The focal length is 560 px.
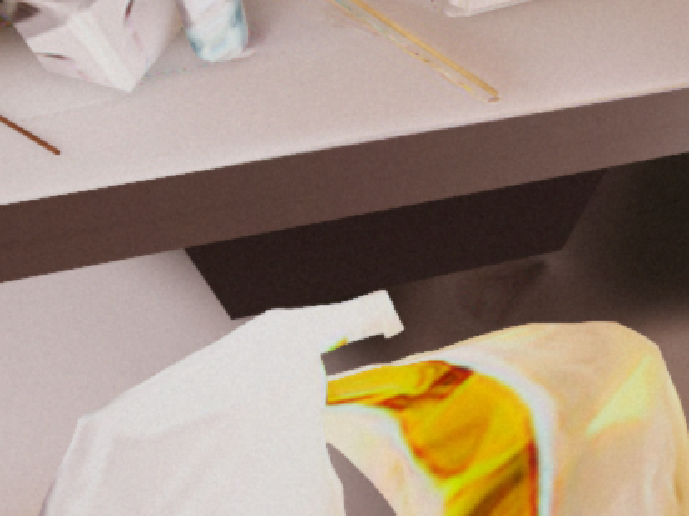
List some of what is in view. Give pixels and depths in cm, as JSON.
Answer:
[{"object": "white desk organiser", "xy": [109, 12], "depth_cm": 37.9}]

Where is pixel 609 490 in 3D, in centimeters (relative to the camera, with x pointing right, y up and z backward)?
(15.4, -13.4, -31.9)

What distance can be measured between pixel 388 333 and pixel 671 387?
20.7 cm

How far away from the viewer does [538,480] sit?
1.061 feet

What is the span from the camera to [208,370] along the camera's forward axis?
0.994ft

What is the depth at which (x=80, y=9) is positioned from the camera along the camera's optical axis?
1.186 feet

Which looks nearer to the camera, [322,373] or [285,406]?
[285,406]

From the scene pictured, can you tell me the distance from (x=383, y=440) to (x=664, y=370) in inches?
7.33

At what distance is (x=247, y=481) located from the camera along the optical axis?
11.96 inches

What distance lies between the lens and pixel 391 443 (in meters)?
0.338

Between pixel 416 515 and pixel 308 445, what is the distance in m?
0.073

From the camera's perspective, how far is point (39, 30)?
0.395 metres

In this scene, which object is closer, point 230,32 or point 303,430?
point 303,430

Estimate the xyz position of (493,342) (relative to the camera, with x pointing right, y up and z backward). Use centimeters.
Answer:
(10.1, -5.6, -37.2)

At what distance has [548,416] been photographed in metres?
0.330

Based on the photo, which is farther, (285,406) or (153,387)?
(285,406)

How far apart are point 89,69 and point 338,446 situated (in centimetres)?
31.2

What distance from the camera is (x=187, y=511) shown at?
0.272m
